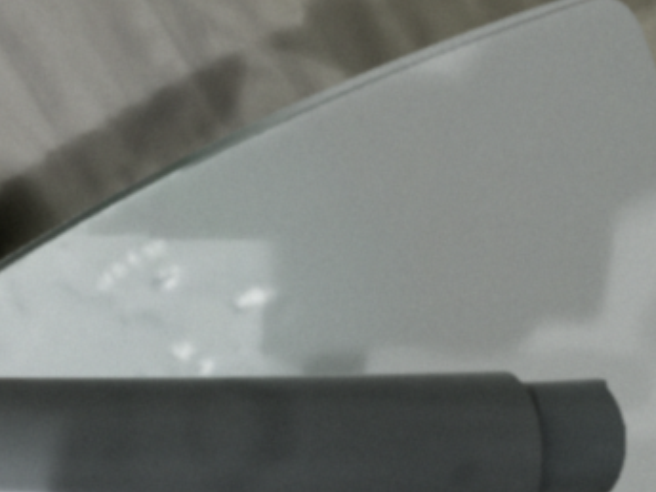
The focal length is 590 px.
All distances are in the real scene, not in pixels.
Checking: how far is the spot at <193, 382> from the spot at <388, 405>? No need to be exact.
Answer: They're about 3 centimetres apart.
What distance is there between the spot at <69, 489> and the spot at <496, 451>? No need to be exact.
Answer: approx 6 centimetres
Give me the range from the camera to the spot at <61, 452>. No need to be exact.
Answer: Maybe 7 centimetres.
